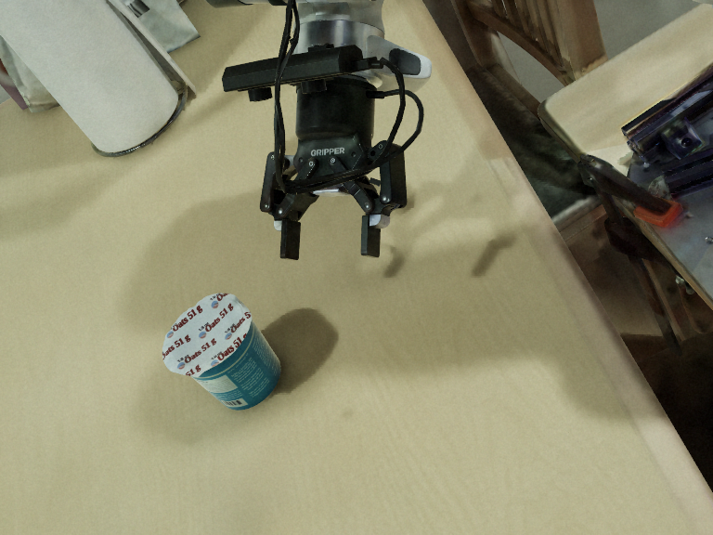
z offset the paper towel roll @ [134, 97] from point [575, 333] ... 47.6cm
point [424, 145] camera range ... 127.1cm
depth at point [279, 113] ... 89.7cm
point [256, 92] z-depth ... 103.1cm
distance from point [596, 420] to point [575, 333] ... 9.5cm
